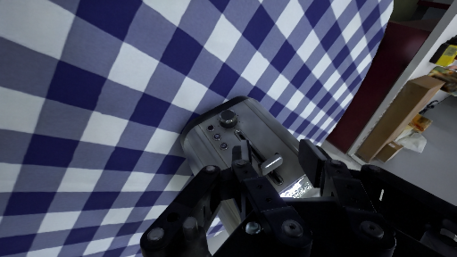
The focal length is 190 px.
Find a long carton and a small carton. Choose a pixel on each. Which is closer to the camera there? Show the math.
Long carton: at (424, 86), depth ~ 78.6 cm
Small carton: at (393, 150), depth ~ 99.1 cm
Comparison: 78.6 < 99.1
Answer: long carton
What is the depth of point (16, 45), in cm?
15.9
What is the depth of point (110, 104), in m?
0.23
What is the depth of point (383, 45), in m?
0.85
